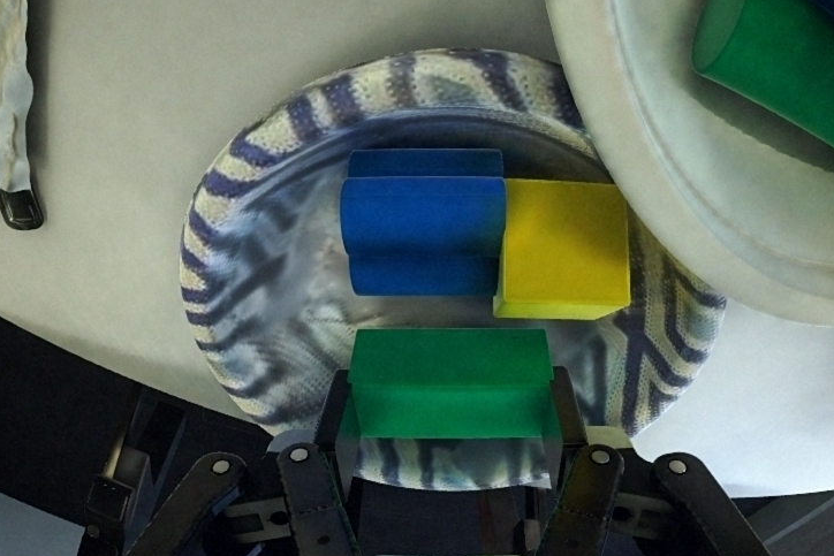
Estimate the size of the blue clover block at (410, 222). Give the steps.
Real size ~ 3.7 cm
Edge pixels: (339, 222), (505, 222)
Apparent size = 505 - 339 = 166 px
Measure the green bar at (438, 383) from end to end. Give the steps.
Real size ~ 5.8 cm
Edge pixels: (348, 383), (549, 383)
Apparent size = 549 - 348 = 201 px
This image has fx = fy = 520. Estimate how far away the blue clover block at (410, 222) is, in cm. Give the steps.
Depth = focal length * real size / apparent size = 520 * 3.7 / 166 = 11.6 cm
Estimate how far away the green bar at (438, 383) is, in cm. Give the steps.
Depth = focal length * real size / apparent size = 520 * 5.8 / 201 = 15.0 cm
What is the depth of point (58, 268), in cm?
16.0
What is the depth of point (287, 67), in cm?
11.7
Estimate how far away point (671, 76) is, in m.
0.103
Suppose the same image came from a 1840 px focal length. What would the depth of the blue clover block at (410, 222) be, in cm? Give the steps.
Depth = focal length * real size / apparent size = 1840 * 3.7 / 166 = 41.0 cm
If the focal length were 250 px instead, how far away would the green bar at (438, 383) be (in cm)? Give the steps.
Depth = focal length * real size / apparent size = 250 * 5.8 / 201 = 7.2 cm
